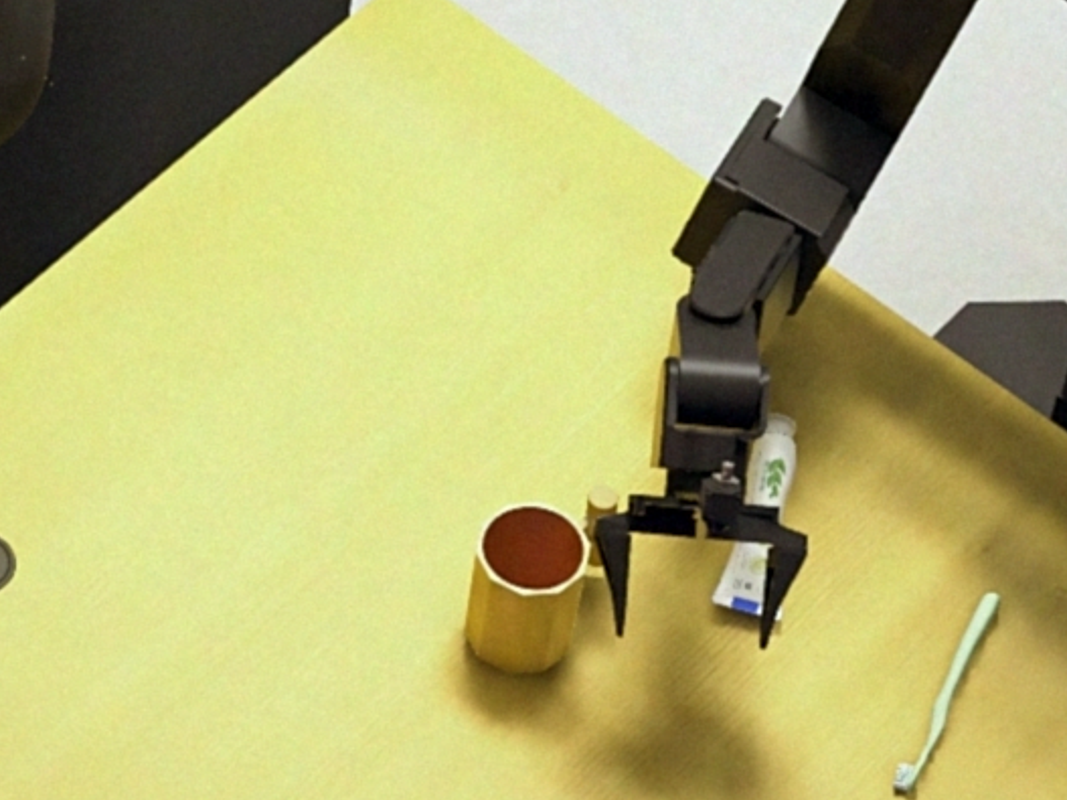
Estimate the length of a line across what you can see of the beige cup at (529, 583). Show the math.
Actual span: about 12.7 cm
Edge pixels: (504, 670), (552, 506)
Span in pixels = sqrt((552 - 504)^2 + (670 - 506)^2) = 171 px
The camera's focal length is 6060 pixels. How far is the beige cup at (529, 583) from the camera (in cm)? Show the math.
Depth = focal length * actual span / span in pixels = 6060 * 12.7 / 171 = 450.1 cm
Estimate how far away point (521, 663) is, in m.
4.40
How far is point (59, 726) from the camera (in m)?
4.33
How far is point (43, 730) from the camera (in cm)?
432.3
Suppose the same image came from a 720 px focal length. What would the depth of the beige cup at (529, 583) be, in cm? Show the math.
Depth = focal length * actual span / span in pixels = 720 * 12.7 / 171 = 53.5 cm
